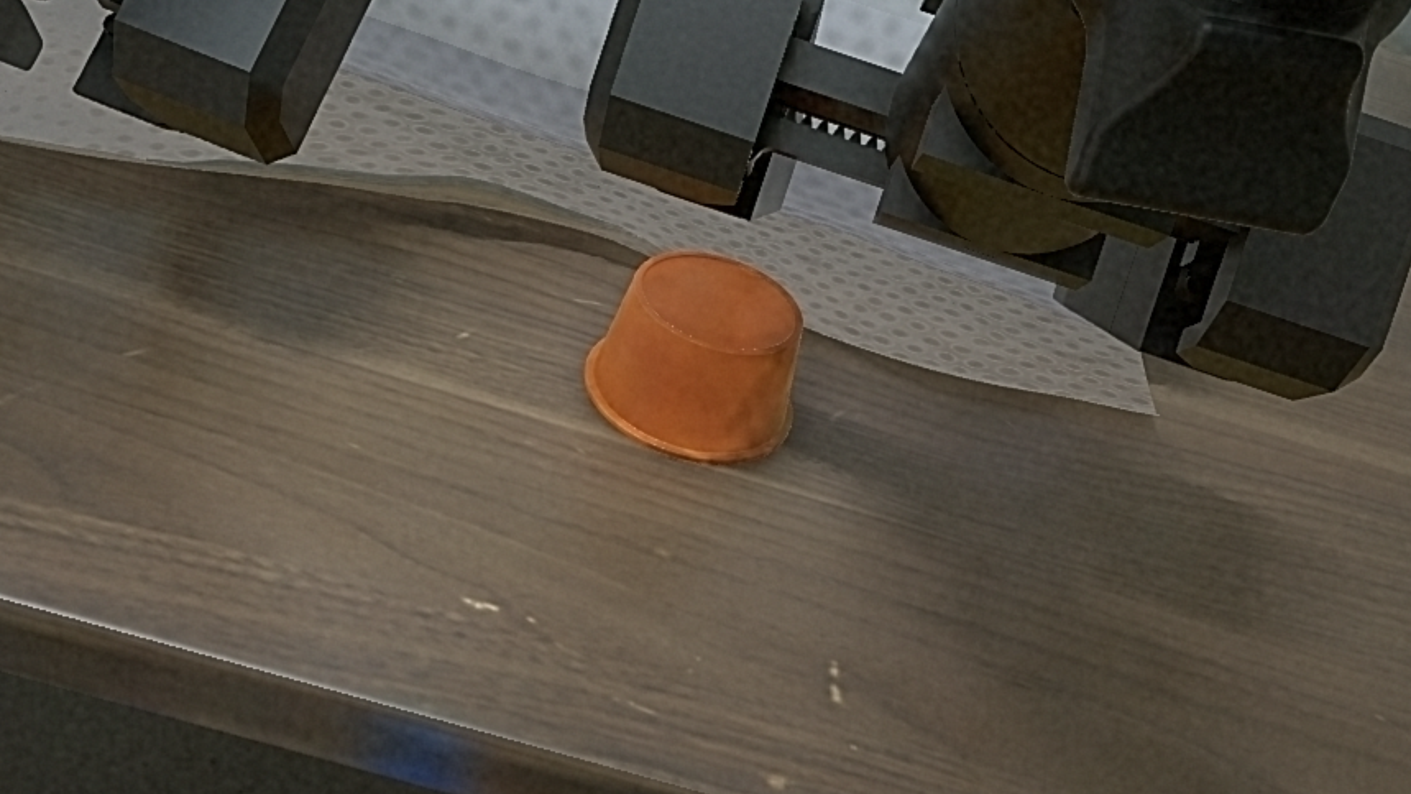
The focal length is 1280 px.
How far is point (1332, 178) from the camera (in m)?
0.17
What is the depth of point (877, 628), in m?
0.32
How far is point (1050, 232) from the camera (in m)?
0.26
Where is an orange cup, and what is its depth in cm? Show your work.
Position in the image: (690, 337)
Opposite edges: (616, 315), (789, 402)
Size in the image = sqrt((789 - 616)^2 + (402 - 315)^2) = 194 px
Actual size ≈ 5.4 cm
Depth = focal length * actual size / size in the image = 1280 * 5.4 / 194 = 35.6 cm
